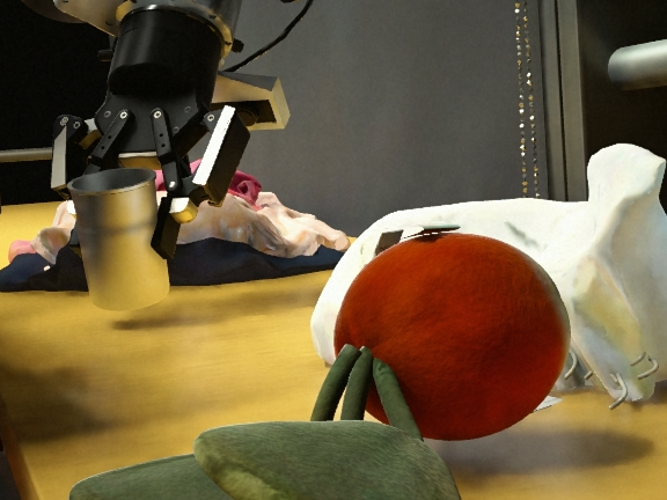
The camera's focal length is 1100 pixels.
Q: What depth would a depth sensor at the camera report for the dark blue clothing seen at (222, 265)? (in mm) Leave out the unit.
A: 926
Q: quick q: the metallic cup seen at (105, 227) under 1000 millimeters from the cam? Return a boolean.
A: true
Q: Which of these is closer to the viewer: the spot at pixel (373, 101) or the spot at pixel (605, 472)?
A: spot at pixel (605, 472)
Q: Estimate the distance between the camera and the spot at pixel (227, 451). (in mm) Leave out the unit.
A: 254
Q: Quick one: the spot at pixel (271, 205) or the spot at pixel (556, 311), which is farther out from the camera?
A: spot at pixel (271, 205)
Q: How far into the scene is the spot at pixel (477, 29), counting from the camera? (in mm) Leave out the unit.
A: 1093
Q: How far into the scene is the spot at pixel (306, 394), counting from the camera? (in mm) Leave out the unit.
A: 486
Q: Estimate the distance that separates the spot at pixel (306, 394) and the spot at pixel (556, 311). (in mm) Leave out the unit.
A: 161
